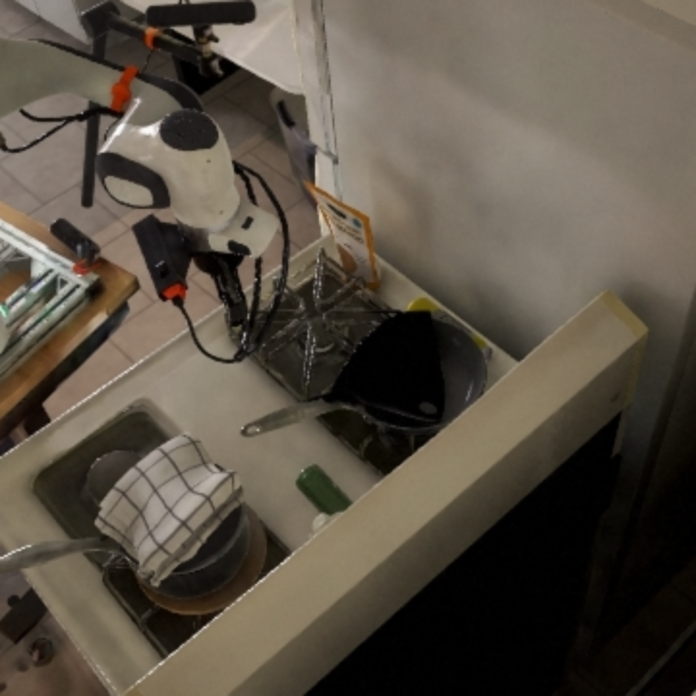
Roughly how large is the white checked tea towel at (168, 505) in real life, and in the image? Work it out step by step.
Physical size: about 15.3 cm
Edges: (125, 549), (212, 462)
Size in pixels = sqrt((212 - 125)^2 + (549 - 462)^2) = 123 px
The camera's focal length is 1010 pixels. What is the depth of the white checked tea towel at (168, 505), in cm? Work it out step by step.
Depth = focal length * physical size / size in pixels = 1010 * 15.3 / 123 = 125.6 cm
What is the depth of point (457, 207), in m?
1.52
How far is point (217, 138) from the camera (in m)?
1.22
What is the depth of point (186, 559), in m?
1.24
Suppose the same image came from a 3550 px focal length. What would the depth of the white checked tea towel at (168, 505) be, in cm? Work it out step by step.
Depth = focal length * physical size / size in pixels = 3550 * 15.3 / 123 = 441.6 cm
